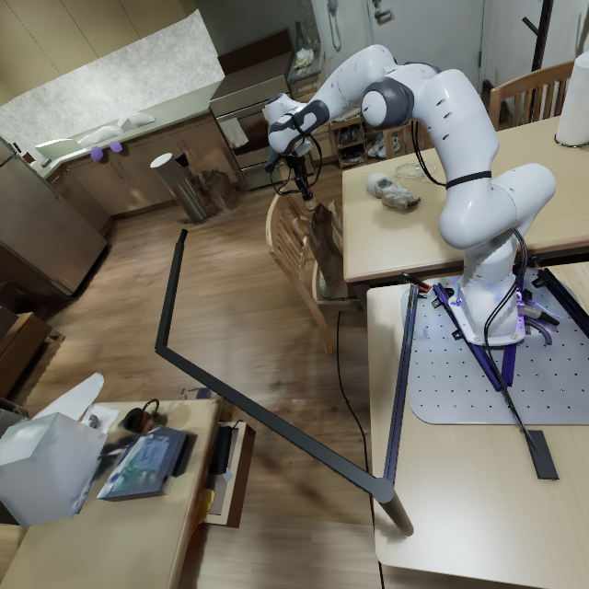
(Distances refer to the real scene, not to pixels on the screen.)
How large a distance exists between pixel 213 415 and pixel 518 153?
1704 mm

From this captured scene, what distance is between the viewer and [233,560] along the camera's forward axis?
1.468m

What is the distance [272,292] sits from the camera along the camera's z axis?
2446 mm

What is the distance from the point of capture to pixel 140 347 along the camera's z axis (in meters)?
2.542

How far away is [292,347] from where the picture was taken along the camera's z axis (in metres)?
2.080

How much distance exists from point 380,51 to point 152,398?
7.270 feet

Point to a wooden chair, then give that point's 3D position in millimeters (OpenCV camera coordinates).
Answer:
[526,80], at (1085, -999, 1546)

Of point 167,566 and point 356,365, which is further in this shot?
point 356,365

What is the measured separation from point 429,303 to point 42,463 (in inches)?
61.03

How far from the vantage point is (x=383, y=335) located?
1.054 metres

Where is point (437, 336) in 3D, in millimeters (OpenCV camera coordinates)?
(423, 124, 979)

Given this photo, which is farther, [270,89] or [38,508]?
[270,89]

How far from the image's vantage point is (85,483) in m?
1.424

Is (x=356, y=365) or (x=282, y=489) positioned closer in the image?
(x=282, y=489)

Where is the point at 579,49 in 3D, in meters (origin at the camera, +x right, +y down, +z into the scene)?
(1.522, -1.311, 1.769)

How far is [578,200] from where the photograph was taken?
44.64 inches

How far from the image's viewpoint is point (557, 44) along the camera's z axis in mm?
1951

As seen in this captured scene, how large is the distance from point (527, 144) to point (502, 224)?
1.022 metres
